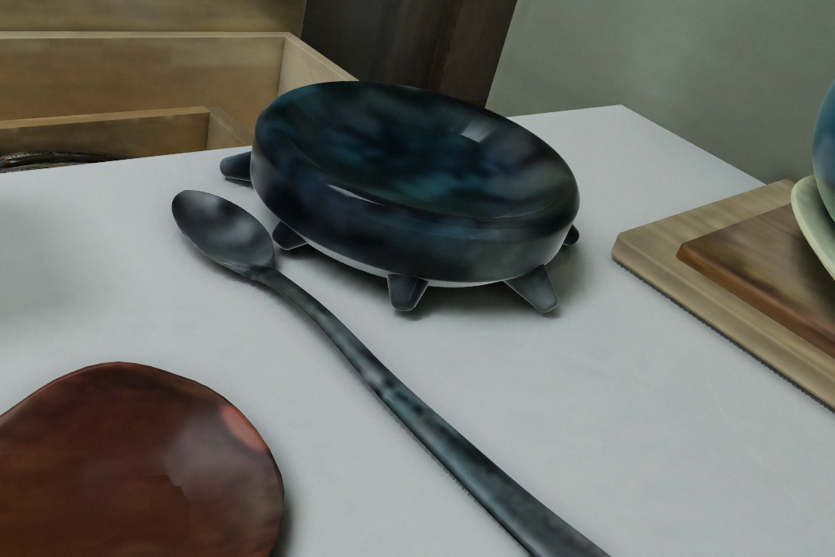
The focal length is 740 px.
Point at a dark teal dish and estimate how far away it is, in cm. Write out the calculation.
Pixel: (456, 213)
Edge pixels: (251, 148), (560, 246)
Size in the image = sqrt((560 - 251)**2 + (246 - 148)**2) = 324 px
True size ~ 11.8 cm
Depth = focal length * true size / size in the image = 740 * 11.8 / 324 = 27.0 cm
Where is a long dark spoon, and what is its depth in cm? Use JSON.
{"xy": [229, 236], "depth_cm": 26.5}
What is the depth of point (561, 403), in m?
0.242
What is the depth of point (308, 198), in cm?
24.7
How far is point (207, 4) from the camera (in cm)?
68.5
